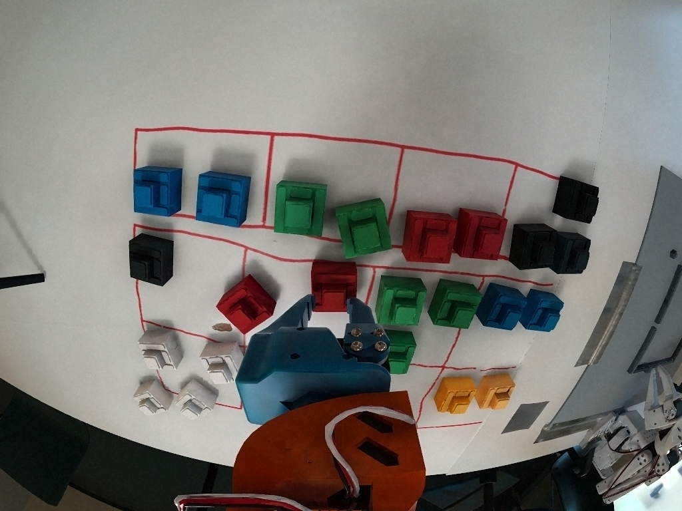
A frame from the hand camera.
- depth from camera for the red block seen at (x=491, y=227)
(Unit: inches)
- Its depth is about 8.0 inches.
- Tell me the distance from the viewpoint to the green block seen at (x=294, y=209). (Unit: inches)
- Roughly 7.3 inches from the viewpoint.
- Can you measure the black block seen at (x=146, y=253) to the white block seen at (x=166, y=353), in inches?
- Straight line: 3.8 inches.
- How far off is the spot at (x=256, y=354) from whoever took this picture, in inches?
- Roughly 5.2 inches.
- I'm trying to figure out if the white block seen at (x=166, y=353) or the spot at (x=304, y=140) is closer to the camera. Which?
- Going with the spot at (x=304, y=140).
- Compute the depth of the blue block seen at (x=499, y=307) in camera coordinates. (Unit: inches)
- I'd estimate 8.9 inches.
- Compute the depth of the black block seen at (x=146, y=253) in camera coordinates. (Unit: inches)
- Maybe 8.0 inches.
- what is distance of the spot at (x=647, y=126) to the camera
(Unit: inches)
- About 7.2 inches.
